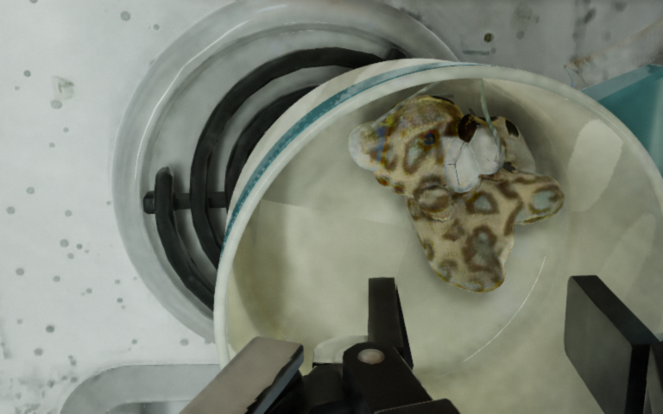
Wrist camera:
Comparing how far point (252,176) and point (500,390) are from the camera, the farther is point (500,390).
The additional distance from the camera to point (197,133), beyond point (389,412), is 119mm.
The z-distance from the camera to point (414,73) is 147mm.
